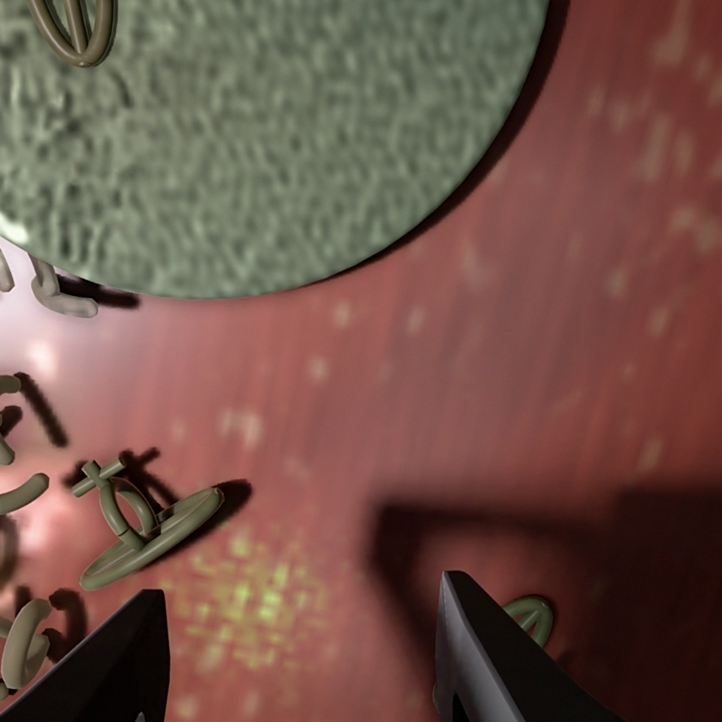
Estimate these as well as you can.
How distant is the point at (38, 642) from the point at (299, 279)?
A. 55 mm B. 84 mm
Answer: B
How distant is the point at (115, 504) from the point at (140, 493) in millimetres?
Answer: 11 mm
How distant is the point at (2, 150) from the point at (247, 207)?
A. 67 mm B. 39 mm
Answer: B
The point at (247, 207) is how far from the camera?
A. 65 mm B. 139 mm
Answer: B
From the viewpoint of this shot, is the point at (68, 124) under 200 mm away?
A. No B. Yes
Answer: B
